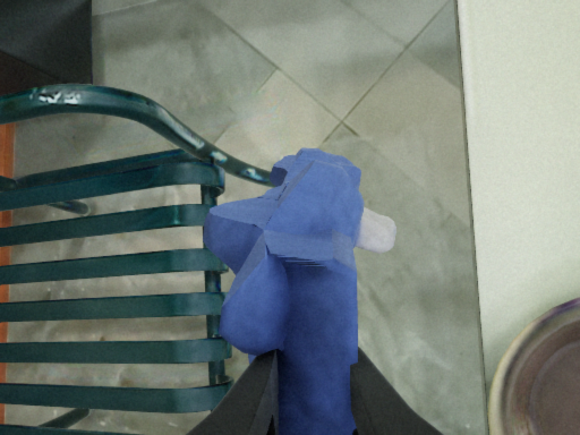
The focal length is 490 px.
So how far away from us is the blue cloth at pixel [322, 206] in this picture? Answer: 112 mm.
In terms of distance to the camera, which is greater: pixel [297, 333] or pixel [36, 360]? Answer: Pixel [36, 360].
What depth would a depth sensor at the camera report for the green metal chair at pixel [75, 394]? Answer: 708 mm.
